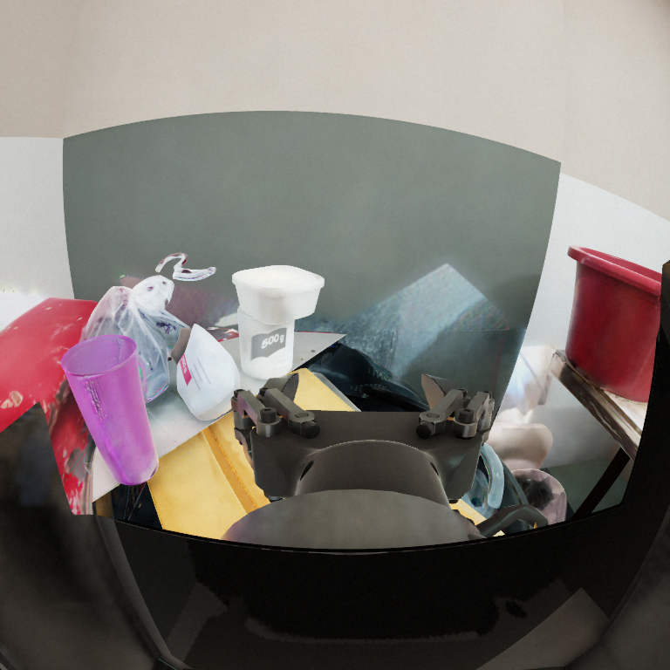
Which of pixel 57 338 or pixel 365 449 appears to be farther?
pixel 57 338

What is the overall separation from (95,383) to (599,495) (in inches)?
61.00

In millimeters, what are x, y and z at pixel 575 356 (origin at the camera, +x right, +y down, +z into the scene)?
(530, 47, 614)

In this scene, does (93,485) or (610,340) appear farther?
(610,340)

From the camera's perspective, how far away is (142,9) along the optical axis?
49.9cm

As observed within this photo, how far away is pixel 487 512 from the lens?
0.570 metres

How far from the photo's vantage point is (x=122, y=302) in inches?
17.02

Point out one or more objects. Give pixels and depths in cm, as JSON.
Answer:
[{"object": "white plastic jar", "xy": [264, 307], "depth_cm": 46.3}, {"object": "white packet", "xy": [197, 363], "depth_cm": 39.5}, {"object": "purple plastic cup", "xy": [119, 413], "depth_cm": 27.4}]

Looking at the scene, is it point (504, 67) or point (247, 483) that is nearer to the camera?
point (247, 483)

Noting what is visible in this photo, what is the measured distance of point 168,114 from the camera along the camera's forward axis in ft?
2.153

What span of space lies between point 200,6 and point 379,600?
1.058 meters

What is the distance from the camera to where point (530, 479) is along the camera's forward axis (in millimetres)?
1116

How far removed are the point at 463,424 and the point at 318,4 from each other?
3.123 ft

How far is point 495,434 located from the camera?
4.000 ft

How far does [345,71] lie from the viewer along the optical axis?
2.085ft

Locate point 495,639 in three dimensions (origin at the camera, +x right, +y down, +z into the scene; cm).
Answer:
(1.1, 2.1, 1.5)

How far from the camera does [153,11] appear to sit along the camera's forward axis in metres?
0.509
